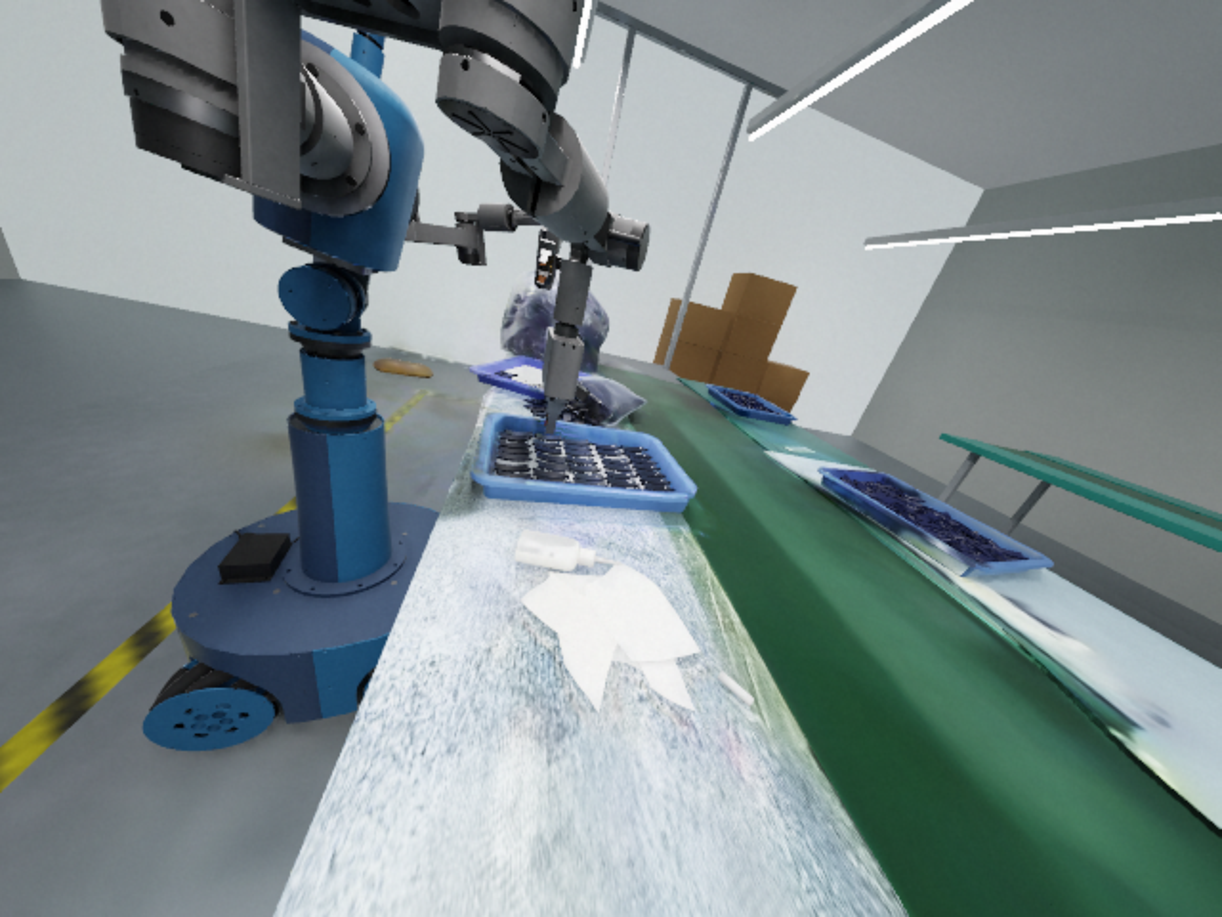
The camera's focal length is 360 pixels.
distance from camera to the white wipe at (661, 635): 0.350 meters
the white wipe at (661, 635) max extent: 0.110 meters
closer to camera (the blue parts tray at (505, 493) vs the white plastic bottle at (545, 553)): The white plastic bottle
